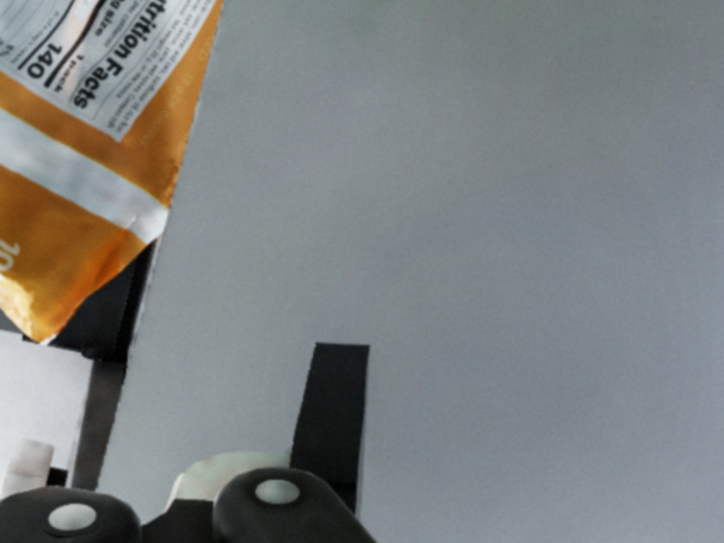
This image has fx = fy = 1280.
### By how much does the camera's distance to the spot at pixel x=75, y=87 exceed its distance to the spot at pixel x=452, y=416, in metres?
0.131 m

### Estimate the true distance between the spot at pixel x=14, y=141 and the spot at pixel x=235, y=493. (Unit: metres)
0.258 m

### Tell me how far into the scene the spot at pixel x=14, y=141 sits, measured from the camera. (Unit: metres)
0.357 m

### Who is nearer to the camera, the spot at pixel x=244, y=3 or the spot at pixel x=235, y=493?
the spot at pixel x=235, y=493

### From this vantage point, how far off is the spot at pixel x=700, y=98, in metres?
0.223 m

### Can you tell if the spot at pixel x=149, y=459 is more than 0.11 m away from the camera?
yes

